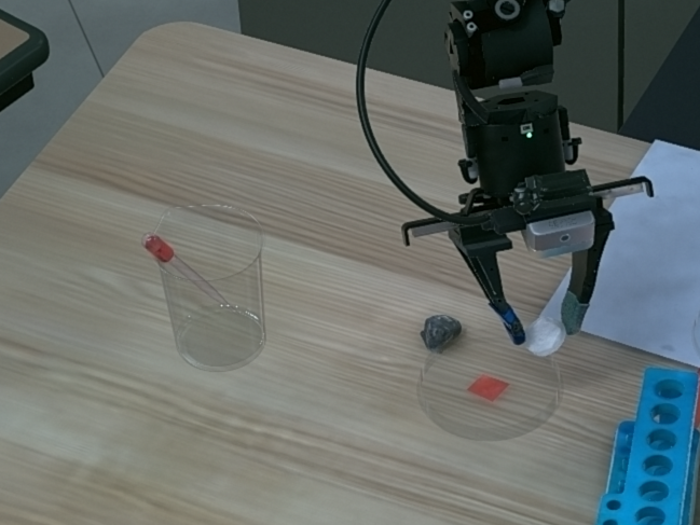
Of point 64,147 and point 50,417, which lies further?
point 64,147

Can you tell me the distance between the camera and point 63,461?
1977 millimetres

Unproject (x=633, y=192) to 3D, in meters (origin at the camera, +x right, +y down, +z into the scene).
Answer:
(0.186, -0.046, 1.943)

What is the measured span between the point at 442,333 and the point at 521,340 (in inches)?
3.67

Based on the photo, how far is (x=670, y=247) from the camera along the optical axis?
209.5 cm

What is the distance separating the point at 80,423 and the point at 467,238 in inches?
11.67

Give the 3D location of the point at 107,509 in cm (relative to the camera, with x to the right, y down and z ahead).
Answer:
(-15.8, 16.1, 194.3)

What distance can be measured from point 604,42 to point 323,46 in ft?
1.13

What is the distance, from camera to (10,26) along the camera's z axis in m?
2.30

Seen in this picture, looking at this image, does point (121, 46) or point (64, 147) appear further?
point (121, 46)

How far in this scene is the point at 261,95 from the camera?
2249 mm

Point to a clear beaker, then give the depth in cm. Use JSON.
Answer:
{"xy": [236, 333], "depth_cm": 200.6}

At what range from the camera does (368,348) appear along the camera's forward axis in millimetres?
2040

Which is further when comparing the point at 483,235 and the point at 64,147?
the point at 64,147

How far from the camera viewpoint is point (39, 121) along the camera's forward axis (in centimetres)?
342.2

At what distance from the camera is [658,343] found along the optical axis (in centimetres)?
202.4

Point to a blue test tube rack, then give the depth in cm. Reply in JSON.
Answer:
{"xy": [646, 485], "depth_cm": 183.4}

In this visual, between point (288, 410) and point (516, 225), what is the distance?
24.4cm

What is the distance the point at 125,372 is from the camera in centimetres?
203.6
